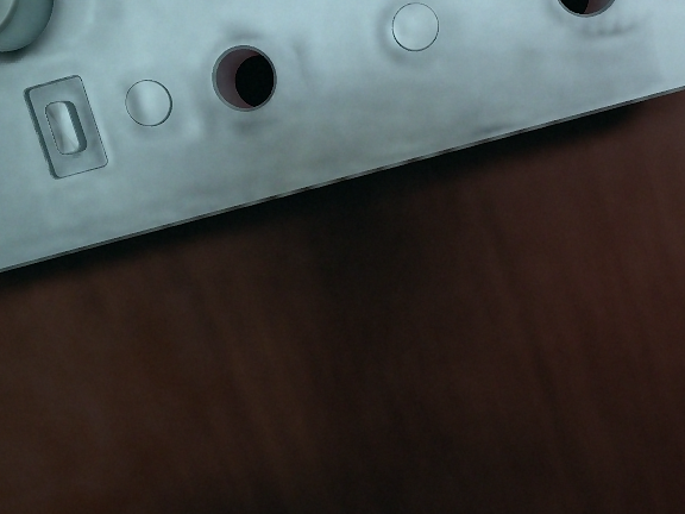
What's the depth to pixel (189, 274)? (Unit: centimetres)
13.0 cm
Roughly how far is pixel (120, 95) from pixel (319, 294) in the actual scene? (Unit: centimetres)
5.1 cm
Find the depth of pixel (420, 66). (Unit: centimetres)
8.8 cm
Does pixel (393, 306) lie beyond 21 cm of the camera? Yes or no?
No
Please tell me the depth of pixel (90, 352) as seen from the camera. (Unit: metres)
0.133 m
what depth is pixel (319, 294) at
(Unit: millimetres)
130 mm
